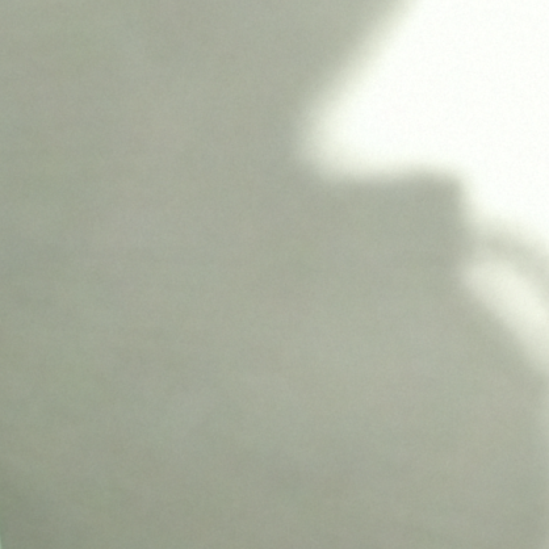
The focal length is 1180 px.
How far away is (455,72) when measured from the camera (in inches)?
8.53

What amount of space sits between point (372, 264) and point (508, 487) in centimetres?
5.7

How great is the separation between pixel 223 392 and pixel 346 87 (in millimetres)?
66

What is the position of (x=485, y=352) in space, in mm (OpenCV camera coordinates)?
(42, 16, 234)

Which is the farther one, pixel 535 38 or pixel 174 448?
pixel 174 448

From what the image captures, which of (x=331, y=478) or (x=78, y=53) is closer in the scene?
(x=78, y=53)

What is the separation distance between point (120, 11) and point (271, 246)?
5.2 cm

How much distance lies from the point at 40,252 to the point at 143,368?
0.031 meters

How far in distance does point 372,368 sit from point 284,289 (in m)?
0.024

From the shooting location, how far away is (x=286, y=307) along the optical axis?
23.3 centimetres

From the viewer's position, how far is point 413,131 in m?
0.221

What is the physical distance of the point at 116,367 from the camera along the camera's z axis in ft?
0.781

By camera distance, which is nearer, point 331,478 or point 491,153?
point 491,153

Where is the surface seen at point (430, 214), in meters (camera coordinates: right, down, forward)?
(0.030, -0.012, 0.225)

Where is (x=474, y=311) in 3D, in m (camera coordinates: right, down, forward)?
(0.040, 0.007, 0.231)

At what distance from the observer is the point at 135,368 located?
23.8 cm

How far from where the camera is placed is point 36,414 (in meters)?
0.242

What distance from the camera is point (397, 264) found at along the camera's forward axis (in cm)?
22.9

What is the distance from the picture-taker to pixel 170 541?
9.86 inches

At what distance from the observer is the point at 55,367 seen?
23.9 centimetres

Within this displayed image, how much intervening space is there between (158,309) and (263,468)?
0.133 feet
